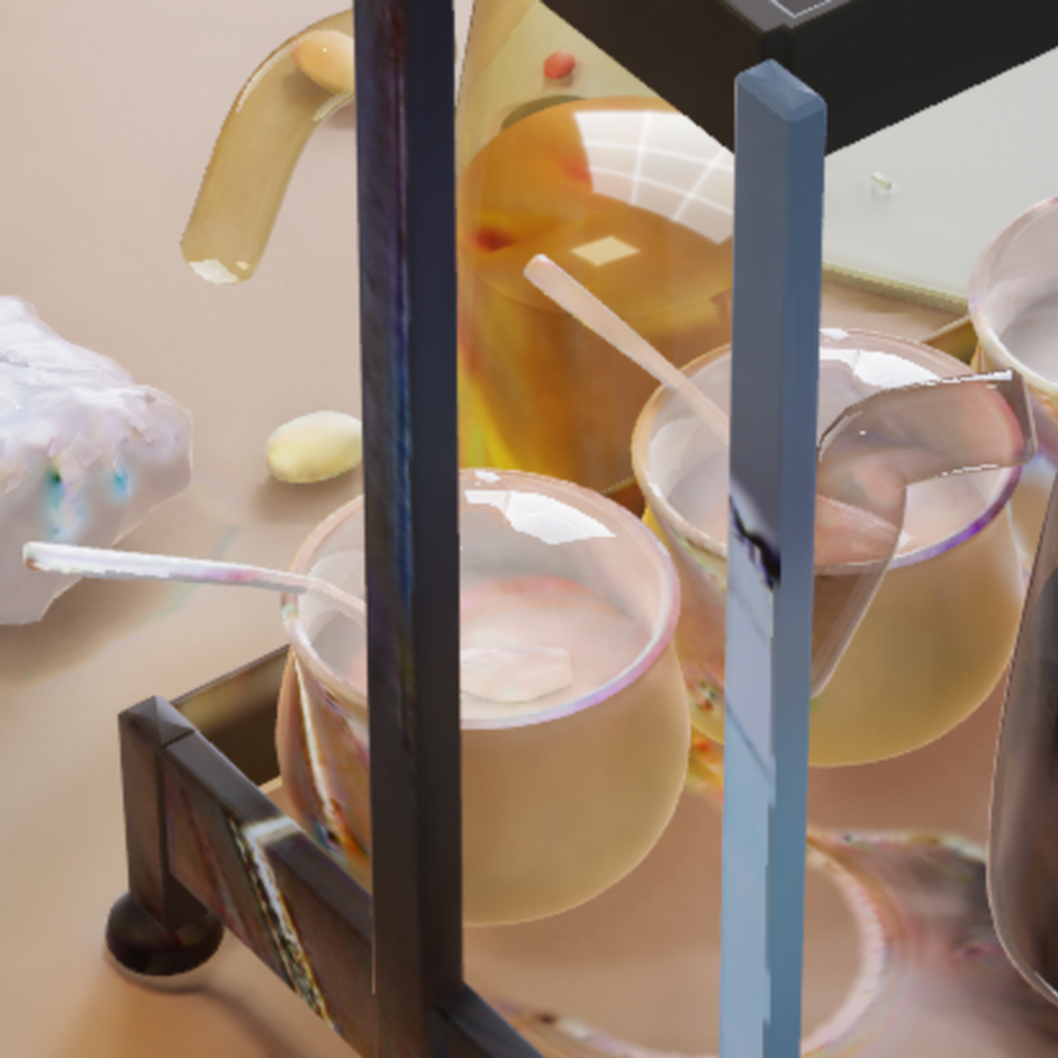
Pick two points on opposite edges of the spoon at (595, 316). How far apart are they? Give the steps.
Physical size ≈ 4.2 cm
Edges: (530, 262), (680, 387)
Size in pixels = √((680 - 530)² + (387 - 262)²) = 195 px
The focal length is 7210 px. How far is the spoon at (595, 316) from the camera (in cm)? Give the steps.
Depth = focal length × physical size / size in pixels = 7210 × 4.2 / 195 = 155.3 cm
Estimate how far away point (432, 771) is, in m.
1.404
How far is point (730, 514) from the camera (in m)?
1.241
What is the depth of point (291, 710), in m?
1.496
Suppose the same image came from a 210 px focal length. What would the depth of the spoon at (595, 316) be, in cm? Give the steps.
Depth = focal length × physical size / size in pixels = 210 × 4.2 / 195 = 4.5 cm
